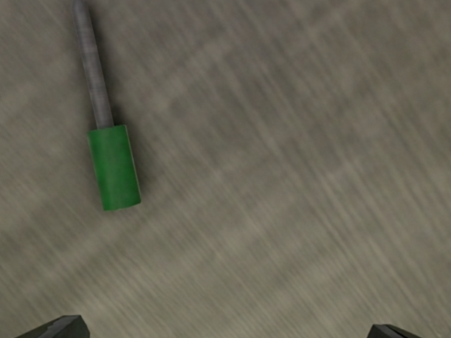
- range to pixel (411,159) from gripper tips: 12.5 cm.
